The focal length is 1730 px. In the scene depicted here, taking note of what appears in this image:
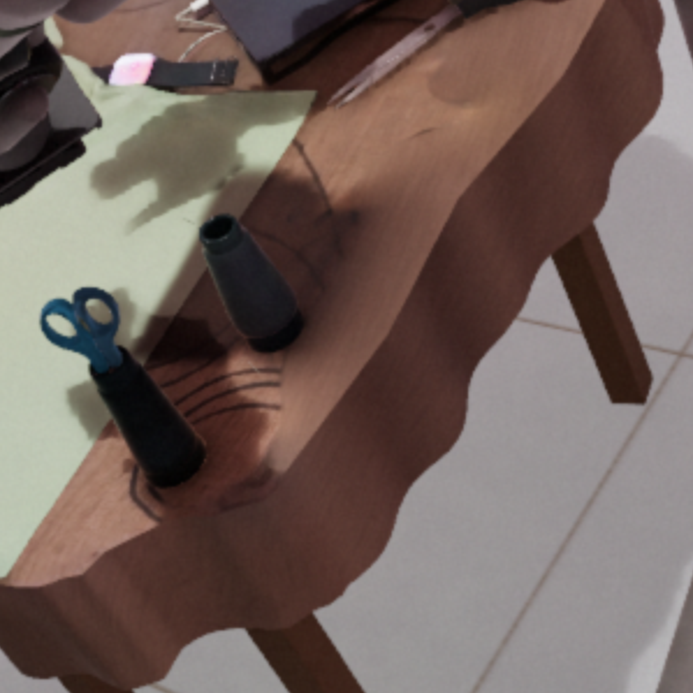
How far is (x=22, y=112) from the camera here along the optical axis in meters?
0.928

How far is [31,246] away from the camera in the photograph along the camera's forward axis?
1.406 meters

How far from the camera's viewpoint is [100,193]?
1.420 metres

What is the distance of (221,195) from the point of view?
1357 mm

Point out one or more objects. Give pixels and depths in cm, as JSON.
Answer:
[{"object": "smartwatch", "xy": [184, 75], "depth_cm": 147.4}, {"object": "dark tapered hollow cylinder", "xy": [249, 311], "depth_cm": 118.4}, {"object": "black tapered hollow cylinder", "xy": [126, 402], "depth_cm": 111.0}, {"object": "small blue scissors", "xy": [91, 348], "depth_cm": 109.3}]

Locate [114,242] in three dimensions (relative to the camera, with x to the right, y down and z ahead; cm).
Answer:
(-18.4, -8.3, 136.7)

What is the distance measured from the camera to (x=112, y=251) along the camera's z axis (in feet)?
4.462

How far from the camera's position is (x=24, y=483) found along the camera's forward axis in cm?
121.2

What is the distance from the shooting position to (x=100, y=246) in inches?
53.93

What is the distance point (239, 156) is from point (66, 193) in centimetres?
16.2

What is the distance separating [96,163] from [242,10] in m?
0.181

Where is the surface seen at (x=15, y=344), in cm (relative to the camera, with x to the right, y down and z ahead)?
(-25.6, -0.2, 132.5)

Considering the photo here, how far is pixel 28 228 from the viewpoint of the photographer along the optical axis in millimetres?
1425
